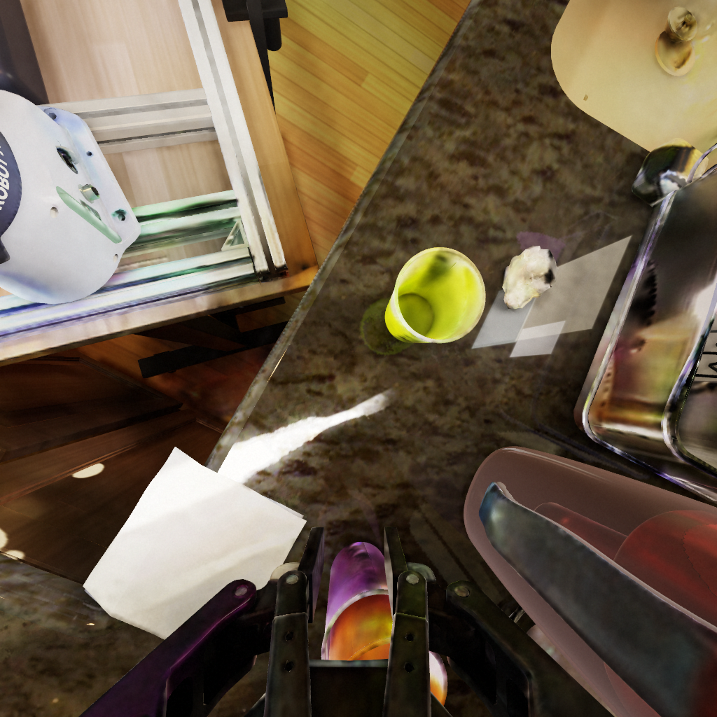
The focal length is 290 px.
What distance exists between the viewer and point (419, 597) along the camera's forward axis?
0.108 m

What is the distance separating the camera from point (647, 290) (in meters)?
0.312

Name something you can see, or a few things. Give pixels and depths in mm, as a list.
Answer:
- purple cup [348, 584]: 240 mm
- crumpled paper towel [522, 281]: 313 mm
- dish rack [657, 378]: 263 mm
- yellow green cup [427, 289]: 308 mm

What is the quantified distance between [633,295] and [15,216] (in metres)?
0.610

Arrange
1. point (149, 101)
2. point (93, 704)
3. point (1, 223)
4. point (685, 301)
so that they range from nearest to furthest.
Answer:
point (93, 704) < point (1, 223) < point (685, 301) < point (149, 101)

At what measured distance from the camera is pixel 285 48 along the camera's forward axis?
125.4 centimetres

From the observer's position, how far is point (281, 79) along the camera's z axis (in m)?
1.245

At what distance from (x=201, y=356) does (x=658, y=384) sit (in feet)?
3.749

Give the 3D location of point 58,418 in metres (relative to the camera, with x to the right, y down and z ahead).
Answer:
(-0.593, 0.118, 0.567)

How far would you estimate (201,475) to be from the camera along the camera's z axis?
0.920ft

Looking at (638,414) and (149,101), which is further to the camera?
(149,101)

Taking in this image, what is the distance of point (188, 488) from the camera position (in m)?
0.278

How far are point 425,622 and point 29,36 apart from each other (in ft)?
2.360

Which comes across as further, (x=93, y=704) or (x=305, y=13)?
(x=305, y=13)

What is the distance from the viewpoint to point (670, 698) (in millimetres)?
95

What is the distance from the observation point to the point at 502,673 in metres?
0.089

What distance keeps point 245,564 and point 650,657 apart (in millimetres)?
297

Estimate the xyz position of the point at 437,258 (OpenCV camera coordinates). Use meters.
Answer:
(0.070, -0.088, 0.253)
